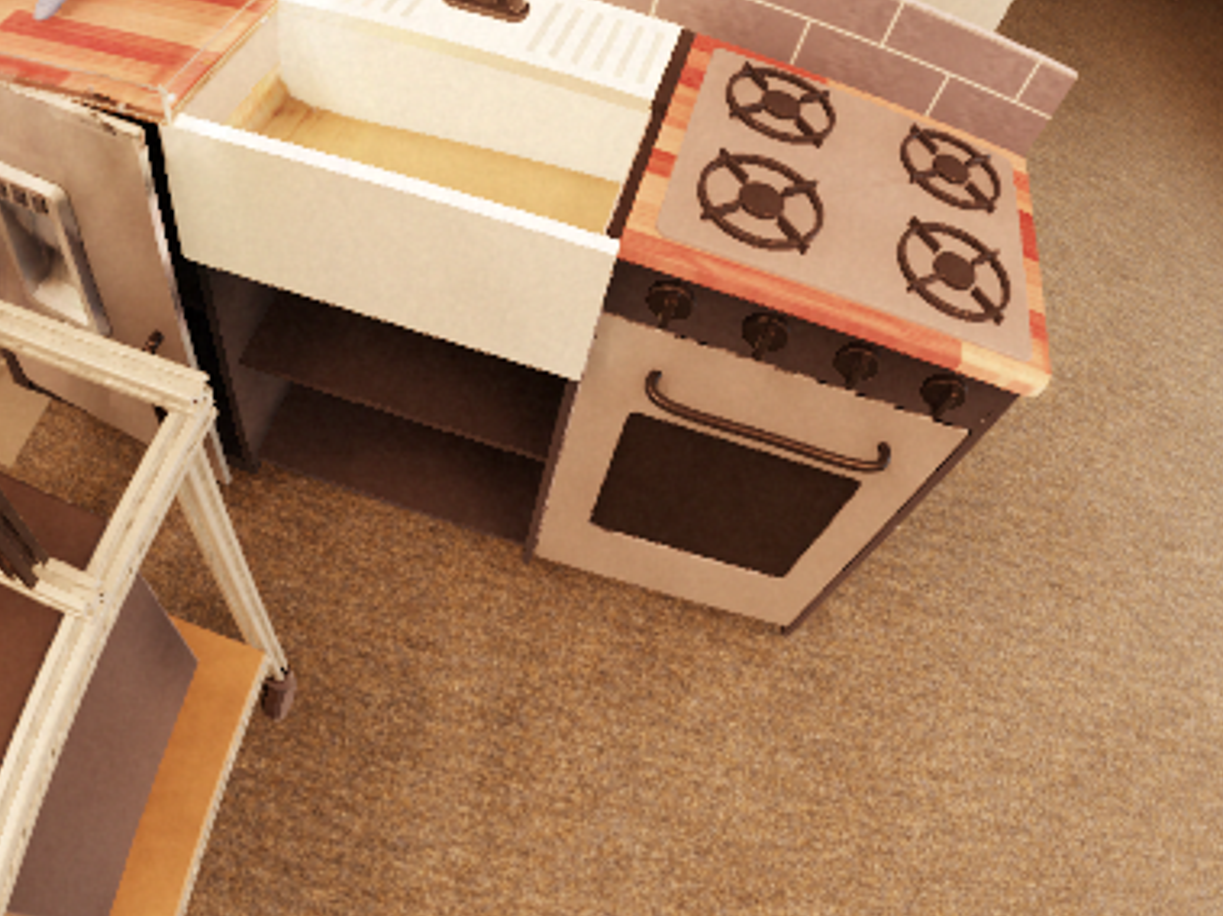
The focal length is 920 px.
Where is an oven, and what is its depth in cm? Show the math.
Position in the image: (656, 469)
Endpoints: (568, 432), (877, 530)
Apparent size = √((877 − 568)² + (530 − 432)²) = 324 px
Real size ≈ 28.8 cm
Depth = focal length × real size / apparent size = 920 × 28.8 / 324 = 81.8 cm
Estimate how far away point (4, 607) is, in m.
0.405
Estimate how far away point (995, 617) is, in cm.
113.2
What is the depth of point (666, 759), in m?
0.915
